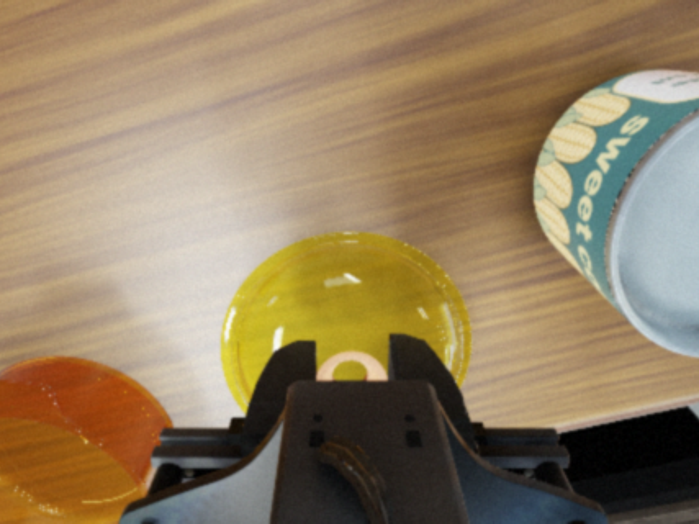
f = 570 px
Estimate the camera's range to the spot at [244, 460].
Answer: Approximately 116 millimetres.
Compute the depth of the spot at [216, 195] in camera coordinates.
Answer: Approximately 184 millimetres.
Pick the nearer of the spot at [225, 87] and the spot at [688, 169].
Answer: The spot at [688, 169].
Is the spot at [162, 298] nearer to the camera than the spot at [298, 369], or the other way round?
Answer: The spot at [298, 369].
